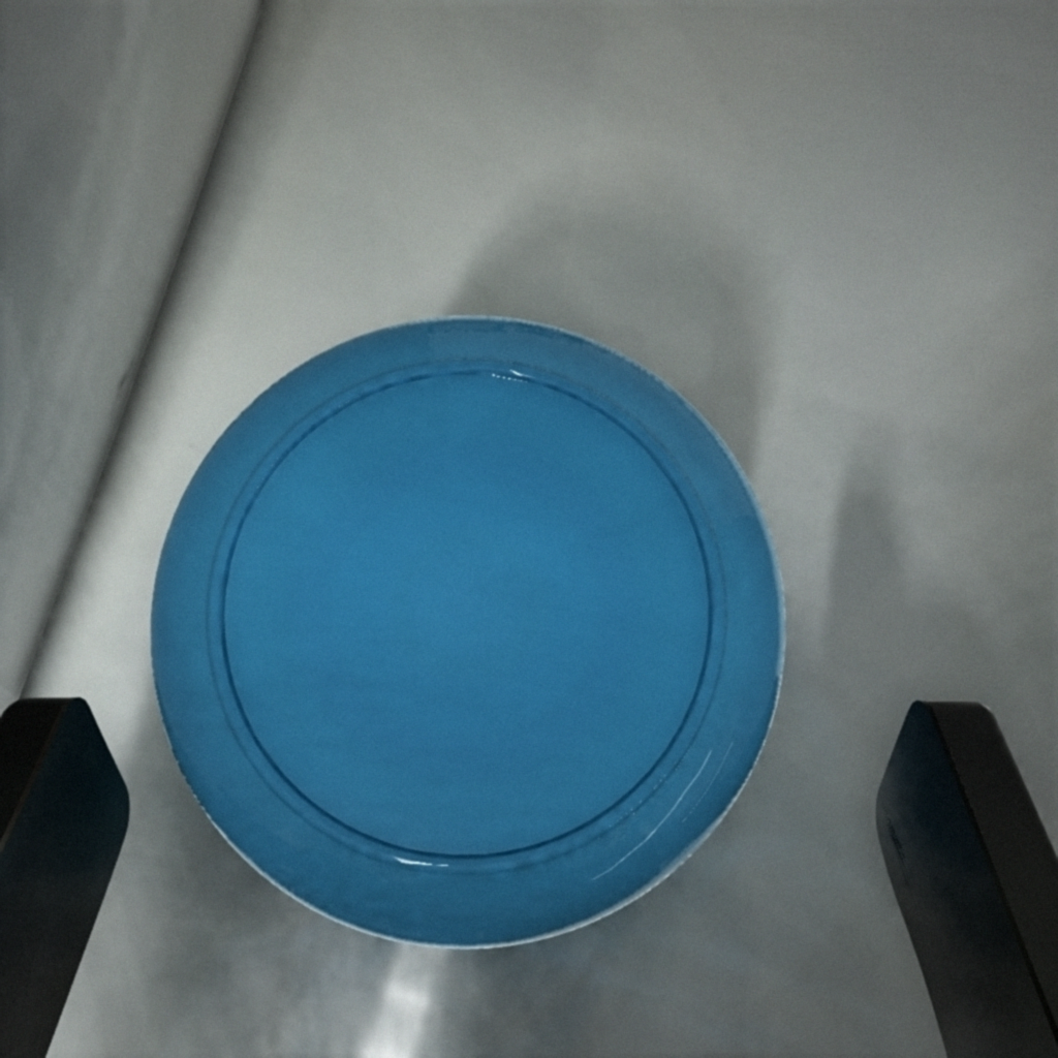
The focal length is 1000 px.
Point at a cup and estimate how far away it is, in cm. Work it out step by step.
Location: (475, 555)
Edge pixels: (242, 857), (693, 406)
Size in pixels = sqrt((693 - 242)^2 + (857 - 406)^2) = 638 px
Physical size ≈ 5.5 cm
Depth = focal length * physical size / size in pixels = 1000 * 5.5 / 638 = 8.6 cm
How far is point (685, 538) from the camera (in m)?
0.087
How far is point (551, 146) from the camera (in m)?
0.191
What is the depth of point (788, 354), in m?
0.182
